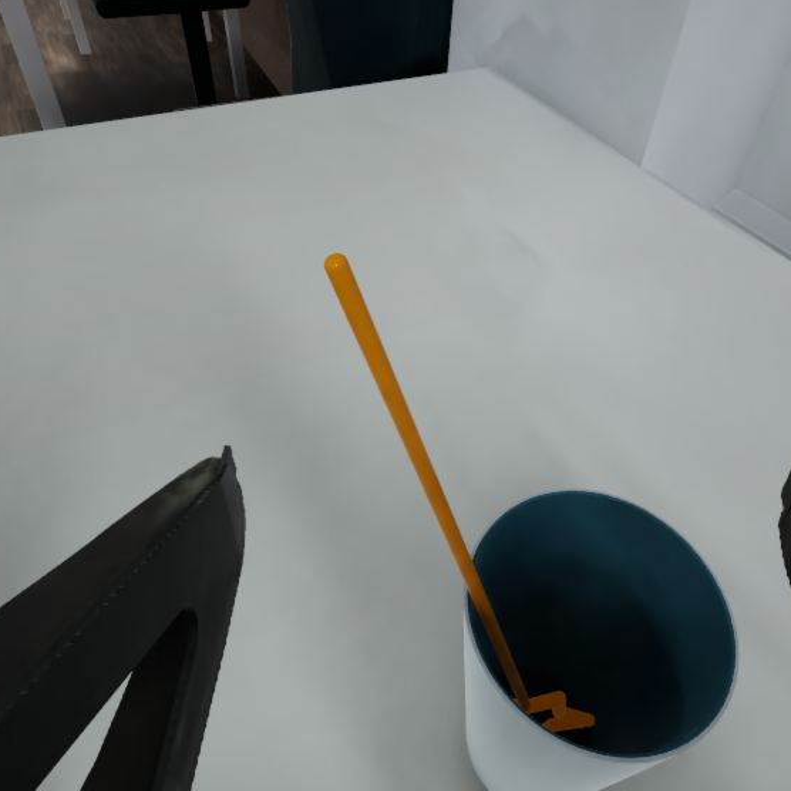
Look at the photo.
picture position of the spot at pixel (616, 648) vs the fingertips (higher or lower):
Lower
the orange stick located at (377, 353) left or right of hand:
Left
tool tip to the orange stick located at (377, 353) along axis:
35 millimetres
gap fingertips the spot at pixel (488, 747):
165 millimetres
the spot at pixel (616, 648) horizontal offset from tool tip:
Right: 58 millimetres
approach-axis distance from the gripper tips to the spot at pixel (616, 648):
77 millimetres
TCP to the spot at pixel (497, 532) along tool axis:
75 millimetres
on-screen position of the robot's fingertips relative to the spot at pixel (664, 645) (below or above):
Above
